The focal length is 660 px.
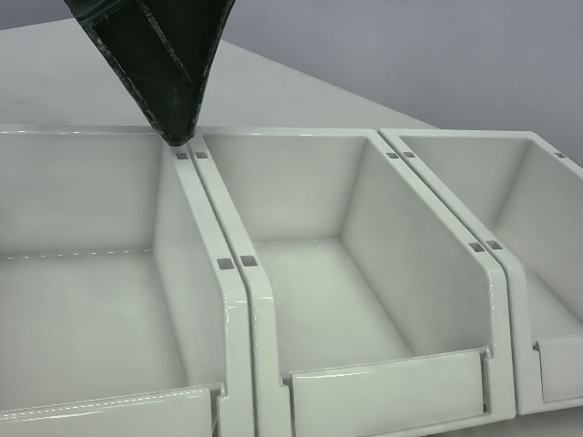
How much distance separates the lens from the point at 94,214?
0.361m

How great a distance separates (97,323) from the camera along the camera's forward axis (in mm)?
328

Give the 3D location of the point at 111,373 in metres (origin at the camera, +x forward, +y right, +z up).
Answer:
(0.303, -0.083, -0.072)

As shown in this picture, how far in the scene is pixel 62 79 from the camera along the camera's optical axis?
22.54 inches

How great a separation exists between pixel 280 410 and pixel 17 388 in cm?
12.1

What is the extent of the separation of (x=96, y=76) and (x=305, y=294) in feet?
1.086

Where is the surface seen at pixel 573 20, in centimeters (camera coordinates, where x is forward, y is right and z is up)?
(57.5, 24.7, 17.4)

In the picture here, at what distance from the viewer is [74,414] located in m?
0.226

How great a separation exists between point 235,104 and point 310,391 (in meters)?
0.381

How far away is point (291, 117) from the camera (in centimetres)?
59.0

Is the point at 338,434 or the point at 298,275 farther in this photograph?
the point at 298,275

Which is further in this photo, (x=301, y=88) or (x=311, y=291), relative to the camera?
(x=301, y=88)

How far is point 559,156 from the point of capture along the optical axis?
424 millimetres

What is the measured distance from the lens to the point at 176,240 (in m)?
0.321

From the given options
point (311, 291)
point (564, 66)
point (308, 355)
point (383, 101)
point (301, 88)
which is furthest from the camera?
point (383, 101)

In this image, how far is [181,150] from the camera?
0.335m

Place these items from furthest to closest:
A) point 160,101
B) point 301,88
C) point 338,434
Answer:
1. point 301,88
2. point 160,101
3. point 338,434

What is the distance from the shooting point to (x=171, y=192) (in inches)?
12.95

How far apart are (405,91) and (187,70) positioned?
0.427m

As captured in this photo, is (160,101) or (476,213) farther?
(476,213)

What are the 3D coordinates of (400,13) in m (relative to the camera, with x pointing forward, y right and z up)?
(0.660, 0.109, 0.206)

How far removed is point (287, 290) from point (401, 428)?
0.124 m

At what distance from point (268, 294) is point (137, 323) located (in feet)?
0.355
